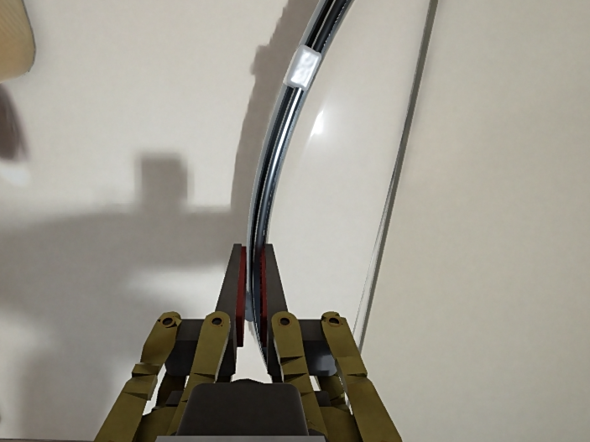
* **camera depth of the spot at pixel 297,345 (cm):** 10.1
* **depth of the spot at pixel 248,260 (cm):** 17.4
* **the spot at pixel 149,366 distance from viewpoint (cm):** 8.6
* **farther from lens, the spot at pixel 253,217 or the spot at pixel 285,126:** spot at pixel 253,217
